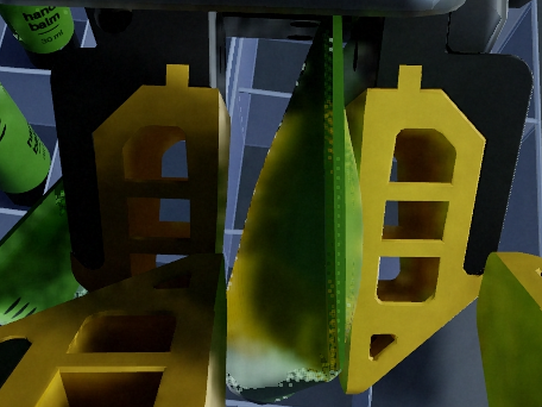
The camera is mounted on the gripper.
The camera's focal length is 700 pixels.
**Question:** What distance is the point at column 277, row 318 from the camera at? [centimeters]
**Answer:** About 8.6 centimeters.

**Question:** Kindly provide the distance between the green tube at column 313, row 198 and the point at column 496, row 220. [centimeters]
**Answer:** About 5.4 centimeters.

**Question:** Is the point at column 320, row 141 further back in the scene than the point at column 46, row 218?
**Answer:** No.

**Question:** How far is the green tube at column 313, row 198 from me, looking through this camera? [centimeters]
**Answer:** About 7.9 centimeters.

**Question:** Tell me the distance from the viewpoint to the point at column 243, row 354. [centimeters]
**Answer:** About 12.6 centimeters.

